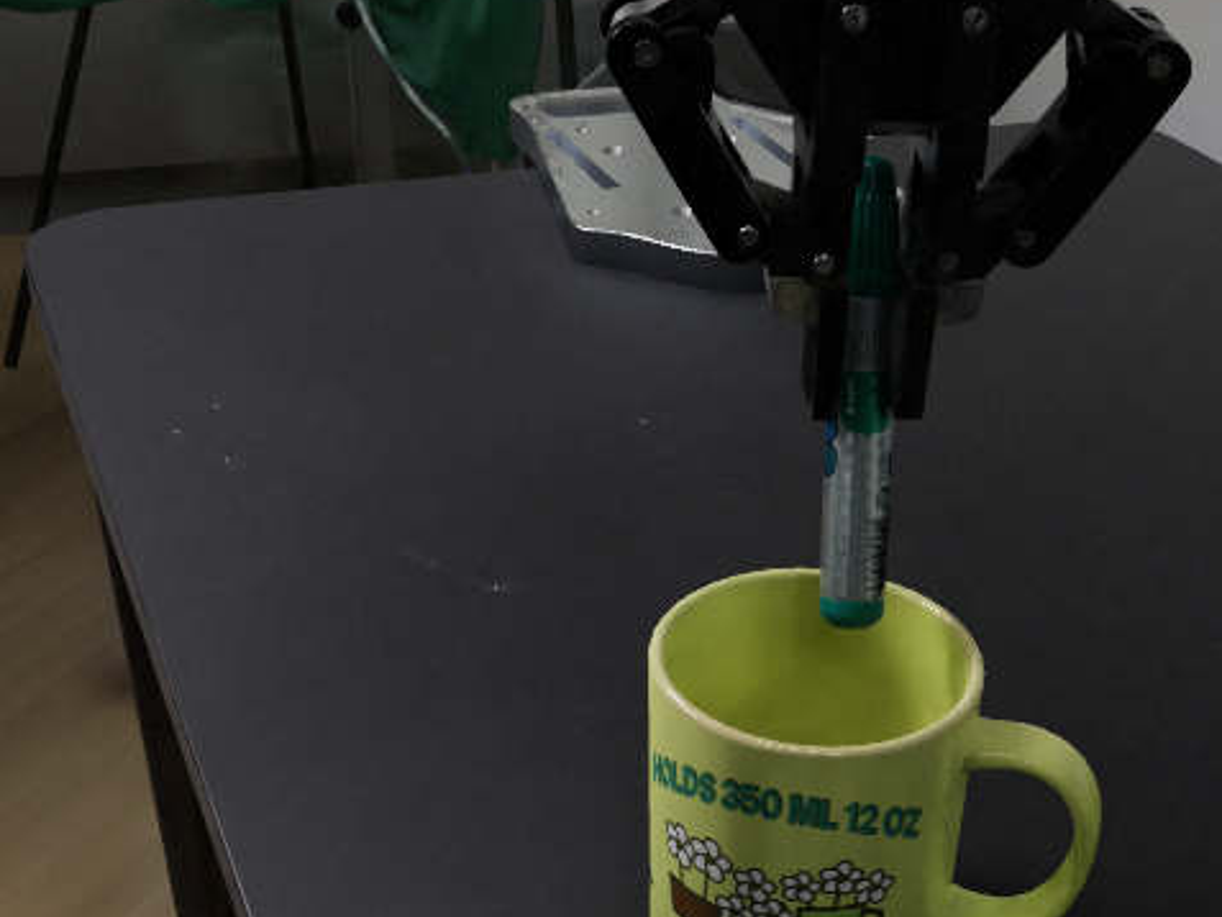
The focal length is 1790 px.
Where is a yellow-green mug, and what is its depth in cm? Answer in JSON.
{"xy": [828, 831], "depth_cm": 44.1}
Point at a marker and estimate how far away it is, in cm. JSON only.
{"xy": [856, 490], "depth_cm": 45.4}
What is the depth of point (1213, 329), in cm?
90.2
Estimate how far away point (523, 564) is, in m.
0.673
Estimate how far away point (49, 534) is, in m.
2.100
